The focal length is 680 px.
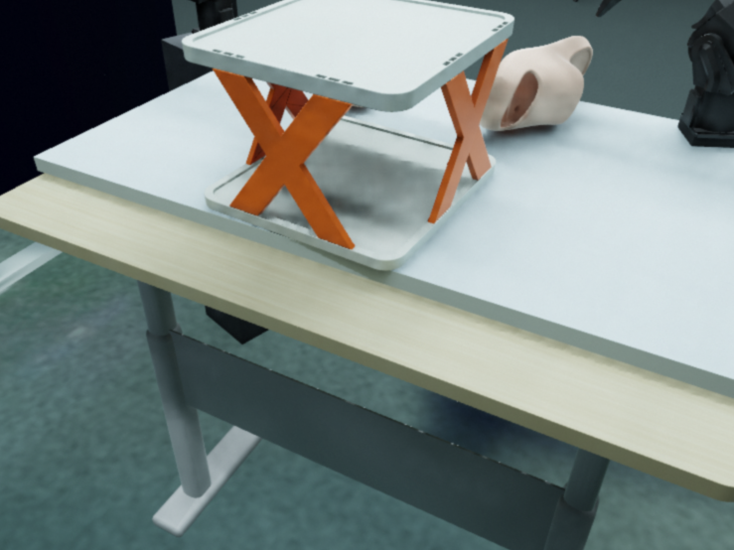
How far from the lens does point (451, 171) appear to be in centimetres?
68.1

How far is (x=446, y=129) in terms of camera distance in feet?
2.950

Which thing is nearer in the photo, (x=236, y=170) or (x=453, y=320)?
(x=453, y=320)

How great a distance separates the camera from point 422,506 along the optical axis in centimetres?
87.6

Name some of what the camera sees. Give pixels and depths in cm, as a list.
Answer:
- peach slipper [529, 88]: 88.9 cm

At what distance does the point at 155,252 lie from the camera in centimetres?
69.8

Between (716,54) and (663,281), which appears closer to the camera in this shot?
(663,281)

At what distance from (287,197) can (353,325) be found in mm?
190

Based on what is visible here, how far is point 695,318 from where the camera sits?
59.3cm

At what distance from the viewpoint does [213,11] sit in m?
1.129

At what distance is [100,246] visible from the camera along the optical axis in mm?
706

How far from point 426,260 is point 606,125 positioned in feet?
1.358

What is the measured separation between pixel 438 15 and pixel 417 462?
1.689ft

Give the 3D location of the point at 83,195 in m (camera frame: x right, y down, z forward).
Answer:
(-0.328, -0.093, 0.791)

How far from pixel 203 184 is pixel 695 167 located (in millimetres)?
585

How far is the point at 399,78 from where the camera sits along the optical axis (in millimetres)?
571

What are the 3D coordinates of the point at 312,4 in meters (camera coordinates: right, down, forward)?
(-0.060, -0.297, 0.748)

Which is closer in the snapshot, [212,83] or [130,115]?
[130,115]
